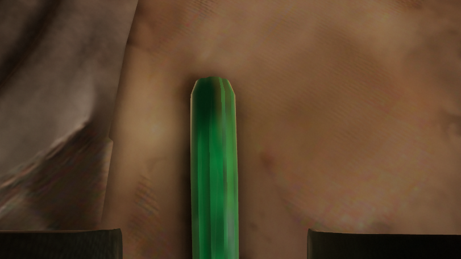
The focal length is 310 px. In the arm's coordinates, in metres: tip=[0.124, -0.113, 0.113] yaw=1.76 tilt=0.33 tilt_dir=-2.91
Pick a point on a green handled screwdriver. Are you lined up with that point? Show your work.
Green handled screwdriver: at (211, 202)
Spot straight below the gripper: (214, 245)
Error right in the picture ≈ -0.001 m
Error up in the picture ≈ 0.013 m
Picture right, in the arm's axes = (cos(yaw), sin(yaw)) = (cos(1.76), sin(1.76)) = (-0.188, 0.982)
Picture up, in the arm's axes = (-sin(yaw), cos(yaw)) = (-0.982, -0.188)
Move = error right × picture right + error up × picture up = -0.001 × (-0.188, 0.982) + 0.013 × (-0.982, -0.188) = (-0.013, -0.003) m
New position = tip + move = (0.124, -0.113) + (-0.013, -0.003) = (0.111, -0.116) m
Length of the move = √((-0.013)² + (-0.003)²) = 0.013 m
Lined up (within 0.02 m)? 0.013 < 0.02, so yes
